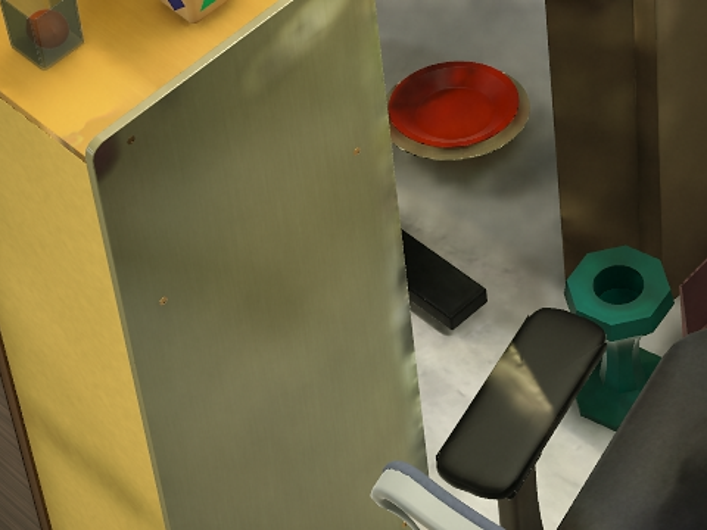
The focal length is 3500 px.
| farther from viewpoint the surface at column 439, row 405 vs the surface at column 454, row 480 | The surface at column 439, row 405. |
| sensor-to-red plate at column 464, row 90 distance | 4.86 m. |
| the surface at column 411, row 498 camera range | 3.20 m. |
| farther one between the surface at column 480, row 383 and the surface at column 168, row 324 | The surface at column 480, row 383. |
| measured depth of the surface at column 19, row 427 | 4.15 m. |
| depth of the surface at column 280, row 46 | 3.62 m. |
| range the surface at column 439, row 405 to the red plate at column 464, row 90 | 0.54 m. |
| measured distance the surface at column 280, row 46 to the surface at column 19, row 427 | 0.75 m. |
